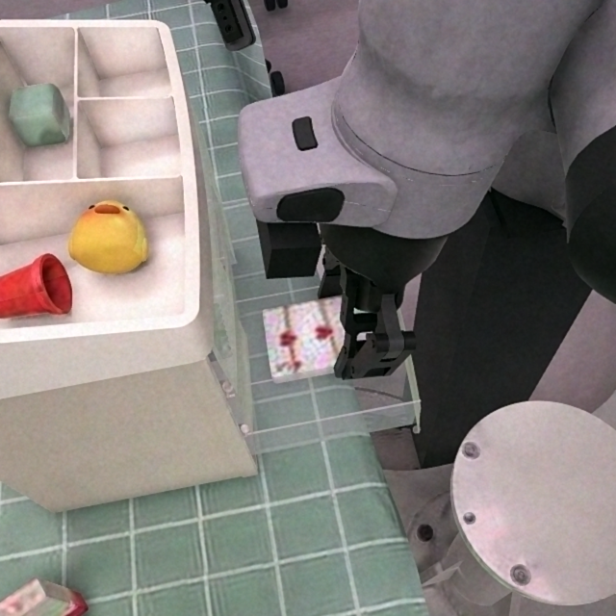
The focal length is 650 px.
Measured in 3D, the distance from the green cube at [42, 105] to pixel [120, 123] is 4.3cm.
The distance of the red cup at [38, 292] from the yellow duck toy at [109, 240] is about 4.0cm.
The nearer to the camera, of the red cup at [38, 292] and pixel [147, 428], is the red cup at [38, 292].
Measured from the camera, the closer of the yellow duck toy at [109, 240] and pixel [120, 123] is the yellow duck toy at [109, 240].
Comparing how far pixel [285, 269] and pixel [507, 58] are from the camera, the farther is pixel [285, 269].
